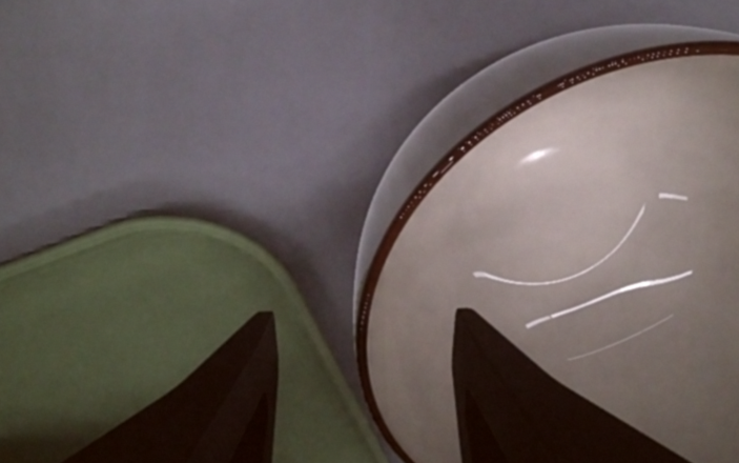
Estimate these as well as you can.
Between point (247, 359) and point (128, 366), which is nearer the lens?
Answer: point (247, 359)
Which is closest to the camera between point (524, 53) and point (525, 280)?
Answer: point (524, 53)
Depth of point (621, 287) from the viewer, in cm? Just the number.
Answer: 18.3
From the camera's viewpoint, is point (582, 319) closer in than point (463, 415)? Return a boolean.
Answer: false
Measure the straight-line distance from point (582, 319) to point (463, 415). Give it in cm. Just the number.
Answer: 9.0
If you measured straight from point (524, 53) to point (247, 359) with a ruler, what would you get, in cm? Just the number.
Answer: 7.5
